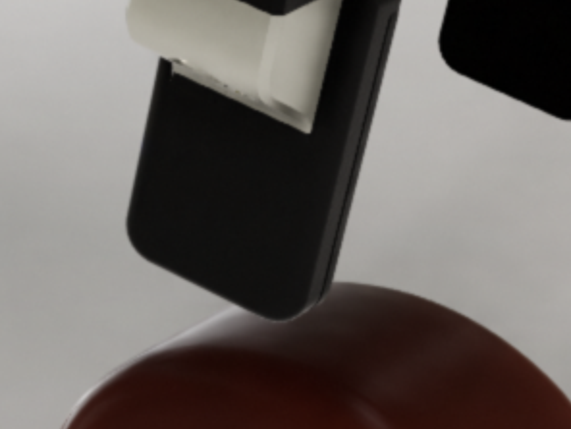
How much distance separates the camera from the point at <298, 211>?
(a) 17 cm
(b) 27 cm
(b) 27 cm
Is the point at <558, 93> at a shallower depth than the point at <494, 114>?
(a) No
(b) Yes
(b) Yes
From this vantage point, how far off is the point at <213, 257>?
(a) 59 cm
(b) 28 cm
(b) 28 cm
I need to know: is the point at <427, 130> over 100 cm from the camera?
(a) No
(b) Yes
(a) No
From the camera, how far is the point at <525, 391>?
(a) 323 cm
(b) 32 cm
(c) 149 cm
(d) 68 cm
(b) 32 cm
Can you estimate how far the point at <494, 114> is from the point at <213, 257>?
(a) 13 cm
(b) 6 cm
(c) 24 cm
(c) 24 cm
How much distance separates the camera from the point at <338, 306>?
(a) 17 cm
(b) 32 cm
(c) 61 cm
(b) 32 cm
